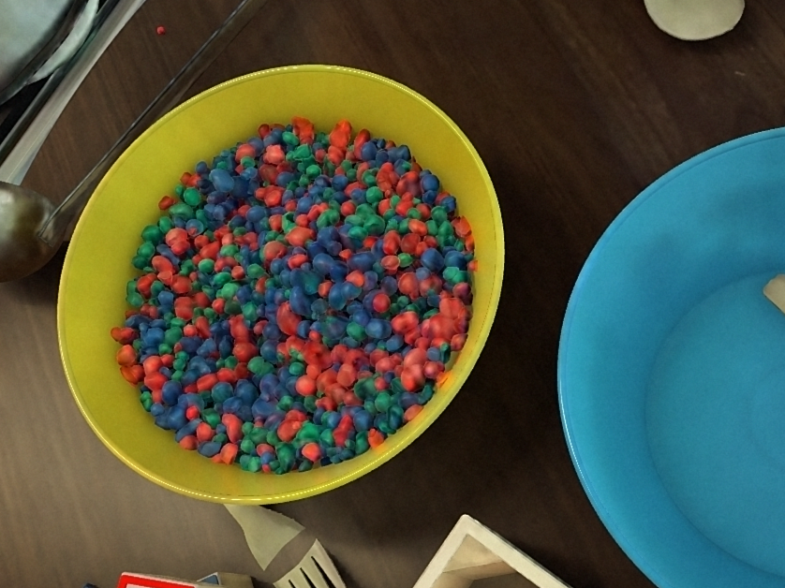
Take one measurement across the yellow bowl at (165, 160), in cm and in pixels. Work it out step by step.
Physical span ~ 17.6 cm
Edge pixels: (112, 453), (448, 117)
Span in pixels = sqrt((448 - 112)**2 + (453 - 117)**2) = 475 px
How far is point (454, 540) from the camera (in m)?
0.28
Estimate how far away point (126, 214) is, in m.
0.36
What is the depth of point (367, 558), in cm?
34.5
